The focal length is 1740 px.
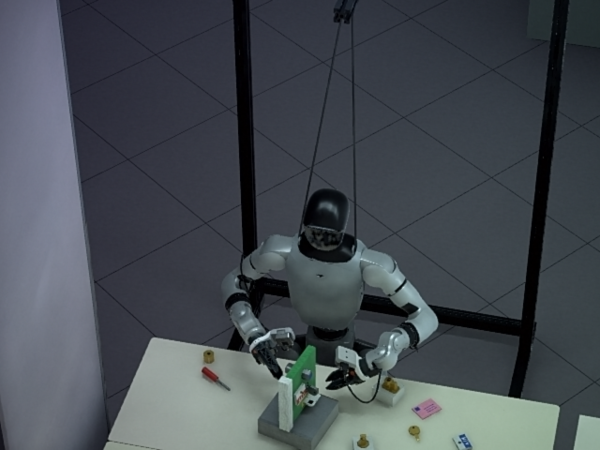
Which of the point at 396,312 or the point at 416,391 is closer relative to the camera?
the point at 416,391

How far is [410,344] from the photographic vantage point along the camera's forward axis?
177.62 inches

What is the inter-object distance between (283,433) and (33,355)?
2.440 ft

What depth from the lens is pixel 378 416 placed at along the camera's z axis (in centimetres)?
452.5

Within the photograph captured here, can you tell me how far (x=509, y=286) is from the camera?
5996 millimetres

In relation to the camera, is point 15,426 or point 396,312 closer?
point 15,426

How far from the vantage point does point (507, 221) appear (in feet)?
20.518

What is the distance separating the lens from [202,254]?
613.5 centimetres

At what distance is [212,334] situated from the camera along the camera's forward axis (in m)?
5.831

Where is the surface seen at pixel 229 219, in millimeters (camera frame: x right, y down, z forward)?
(-256, -19, 6275)

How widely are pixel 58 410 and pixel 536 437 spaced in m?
1.221

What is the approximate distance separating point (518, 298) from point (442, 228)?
438 mm

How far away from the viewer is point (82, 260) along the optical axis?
4268 mm

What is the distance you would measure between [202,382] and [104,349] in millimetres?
1225

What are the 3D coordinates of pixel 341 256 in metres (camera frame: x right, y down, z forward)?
(0.109, 0.082, 4.543)

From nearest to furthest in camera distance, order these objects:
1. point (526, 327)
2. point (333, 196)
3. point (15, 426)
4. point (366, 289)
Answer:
1. point (15, 426)
2. point (333, 196)
3. point (526, 327)
4. point (366, 289)

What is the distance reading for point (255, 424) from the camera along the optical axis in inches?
177.50
